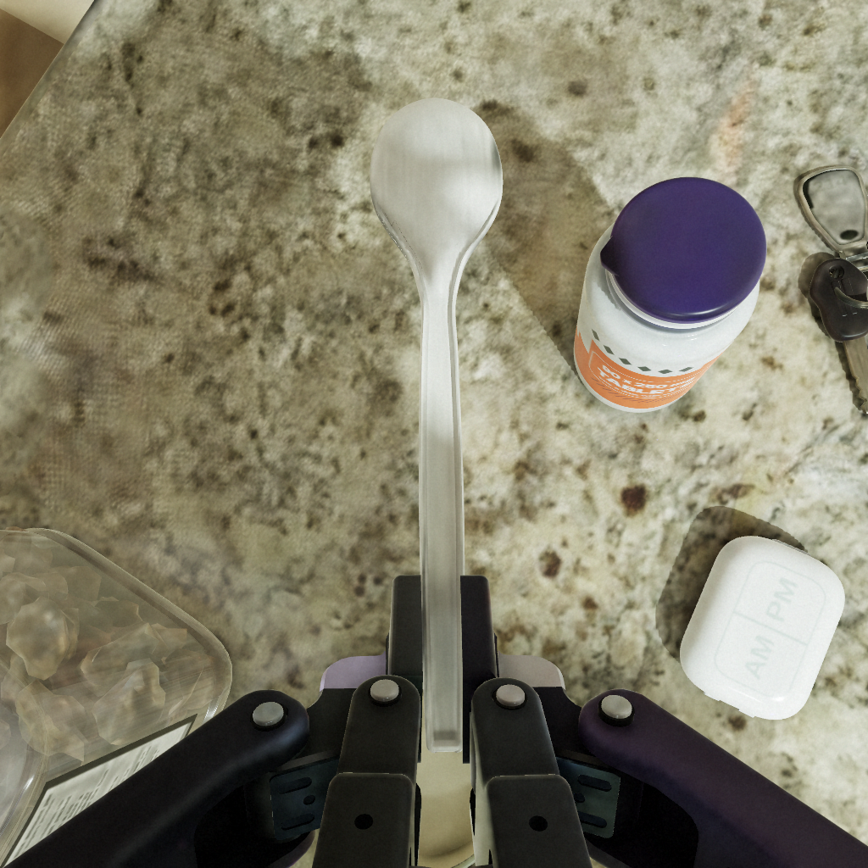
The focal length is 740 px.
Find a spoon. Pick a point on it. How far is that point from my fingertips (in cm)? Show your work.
Where the fingertips would meet: at (444, 611), depth ≈ 17.3 cm
Spoon: at (432, 216), depth ≈ 18.6 cm
Ahead = object depth − fingertip depth = 18.6 − 17.3 = 1.3 cm
Right of the fingertips ≈ -0.3 cm
Down from the fingertips ≈ -9.6 cm
Total distance = √(ahead² + right² + down²) = √(1.3² + (-0.3)² + (-9.6)²) = 9.7 cm
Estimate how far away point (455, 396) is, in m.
0.184
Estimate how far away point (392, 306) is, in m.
0.316
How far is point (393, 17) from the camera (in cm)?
33.9
